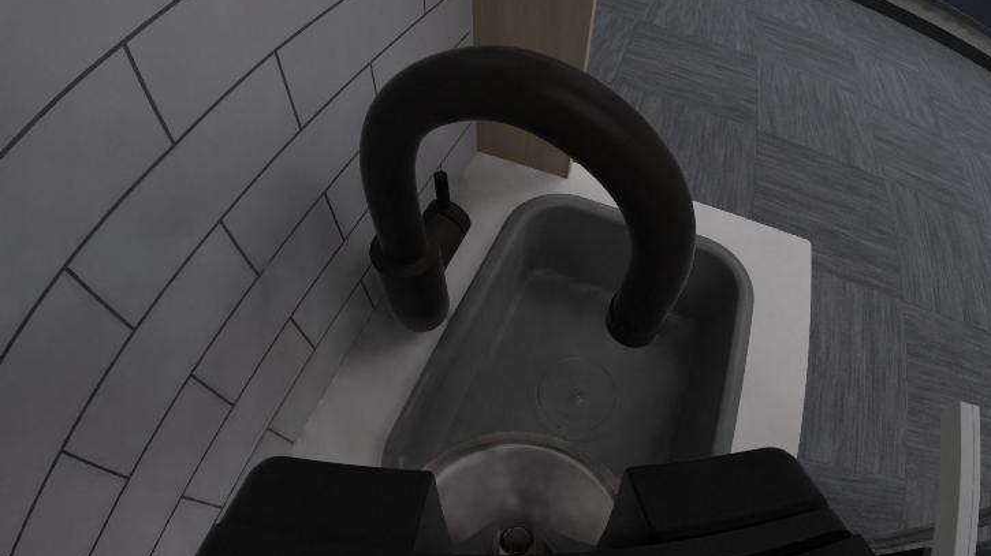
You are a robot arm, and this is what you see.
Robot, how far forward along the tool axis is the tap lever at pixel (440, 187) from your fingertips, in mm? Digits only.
154
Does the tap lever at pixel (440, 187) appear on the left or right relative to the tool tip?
left
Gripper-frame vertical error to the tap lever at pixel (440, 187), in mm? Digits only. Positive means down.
-82
